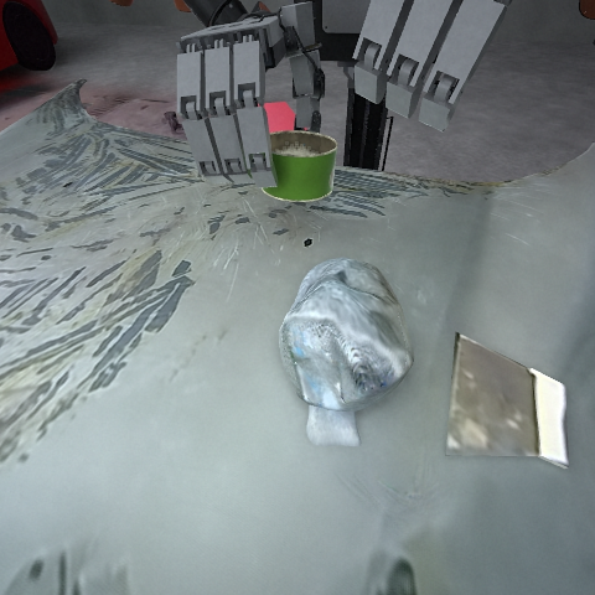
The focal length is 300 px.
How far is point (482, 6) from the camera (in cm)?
19.5
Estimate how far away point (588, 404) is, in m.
0.318
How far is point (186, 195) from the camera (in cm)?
52.9
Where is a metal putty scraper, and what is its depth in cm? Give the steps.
Position in the image: (489, 387)
Edge pixels: (450, 394), (566, 404)
Span in the image = sqrt((566 - 450)**2 + (404 - 394)**2) = 116 px
Actual span ~ 11.7 cm
Depth = focal length * actual span / span in the image = 300 * 11.7 / 116 = 30.3 cm
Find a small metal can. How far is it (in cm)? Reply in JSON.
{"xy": [305, 170], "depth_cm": 35.1}
